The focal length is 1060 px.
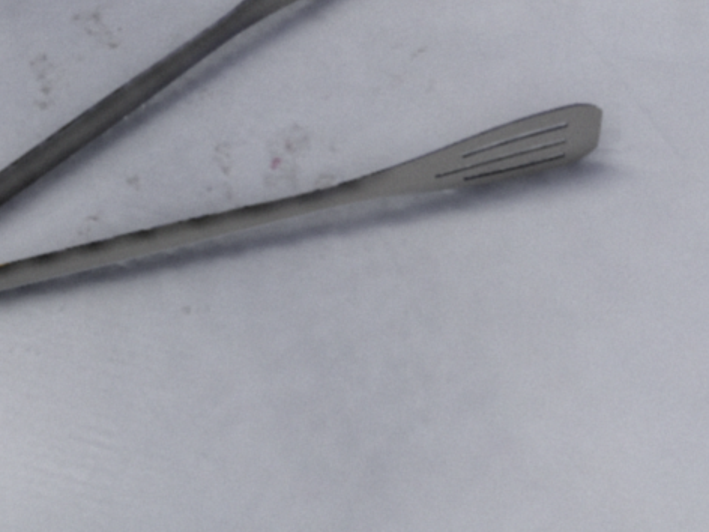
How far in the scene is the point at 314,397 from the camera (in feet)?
1.130

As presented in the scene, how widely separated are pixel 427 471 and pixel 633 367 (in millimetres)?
74

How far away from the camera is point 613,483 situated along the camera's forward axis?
324mm

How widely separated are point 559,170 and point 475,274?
5.3cm

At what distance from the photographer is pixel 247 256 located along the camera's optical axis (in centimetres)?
37.3

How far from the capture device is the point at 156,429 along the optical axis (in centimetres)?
34.3

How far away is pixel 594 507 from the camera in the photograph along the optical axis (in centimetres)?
32.0

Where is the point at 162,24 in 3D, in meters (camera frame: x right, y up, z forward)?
(-0.079, 0.099, 0.433)

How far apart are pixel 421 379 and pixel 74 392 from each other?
11.5 centimetres

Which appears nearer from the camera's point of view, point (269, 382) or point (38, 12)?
point (269, 382)

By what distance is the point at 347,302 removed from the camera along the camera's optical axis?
1.185 feet

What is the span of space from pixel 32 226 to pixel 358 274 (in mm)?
123

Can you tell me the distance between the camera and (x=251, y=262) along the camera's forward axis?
372 millimetres

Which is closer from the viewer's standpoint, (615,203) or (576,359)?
(576,359)

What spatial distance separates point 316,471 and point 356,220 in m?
0.093

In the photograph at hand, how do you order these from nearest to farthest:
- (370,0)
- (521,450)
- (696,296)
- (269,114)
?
1. (521,450)
2. (696,296)
3. (269,114)
4. (370,0)

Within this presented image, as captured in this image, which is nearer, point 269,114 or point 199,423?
point 199,423

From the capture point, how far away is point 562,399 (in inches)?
13.31

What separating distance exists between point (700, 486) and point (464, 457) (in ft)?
0.230

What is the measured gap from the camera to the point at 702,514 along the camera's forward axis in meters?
0.317

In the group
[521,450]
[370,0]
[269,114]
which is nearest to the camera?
[521,450]

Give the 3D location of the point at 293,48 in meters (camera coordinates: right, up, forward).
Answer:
(-0.024, 0.087, 0.421)

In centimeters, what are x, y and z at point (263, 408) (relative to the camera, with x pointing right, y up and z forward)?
(-2.9, -4.6, 34.4)
